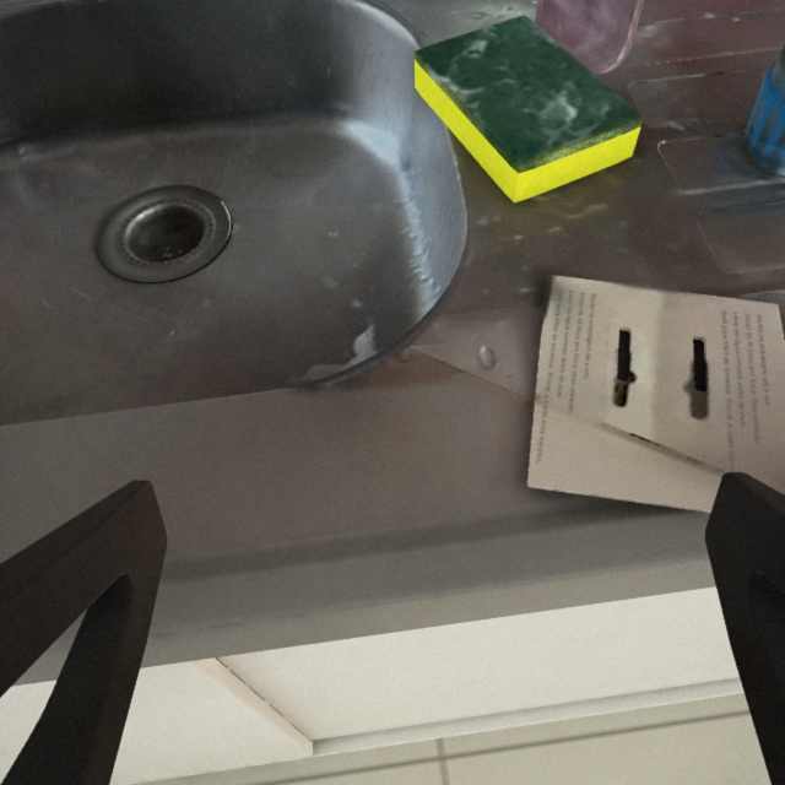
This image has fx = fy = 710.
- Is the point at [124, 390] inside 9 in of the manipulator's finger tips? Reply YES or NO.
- NO
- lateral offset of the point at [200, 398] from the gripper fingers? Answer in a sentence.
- The left-right offset of the point at [200, 398] with respect to the end effector is 5.1 in left.
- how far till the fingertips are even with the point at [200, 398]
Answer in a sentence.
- In the gripper's forward direction, the gap from the tips to the point at [200, 398] measures 10.2 in.
